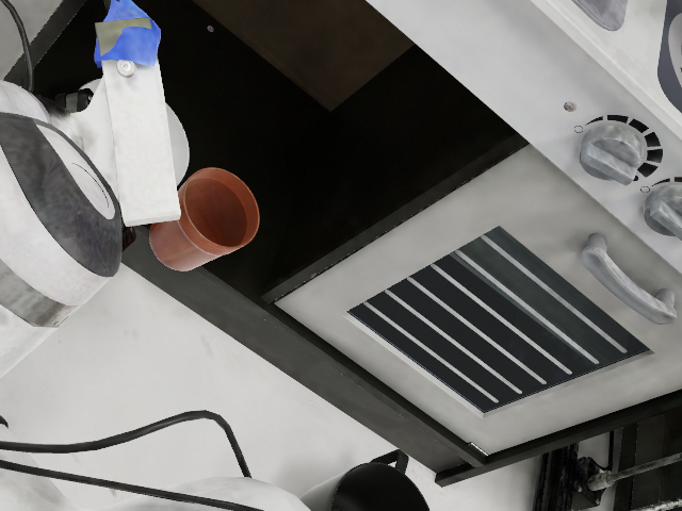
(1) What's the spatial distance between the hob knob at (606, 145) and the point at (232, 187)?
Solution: 34.8 centimetres
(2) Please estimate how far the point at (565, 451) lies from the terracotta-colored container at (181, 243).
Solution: 57.9 centimetres
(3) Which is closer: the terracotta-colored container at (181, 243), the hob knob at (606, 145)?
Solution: the hob knob
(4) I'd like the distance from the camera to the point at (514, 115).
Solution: 73.1 centimetres
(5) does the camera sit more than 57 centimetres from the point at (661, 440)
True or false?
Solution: true
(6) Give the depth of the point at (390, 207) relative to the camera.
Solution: 85.2 centimetres
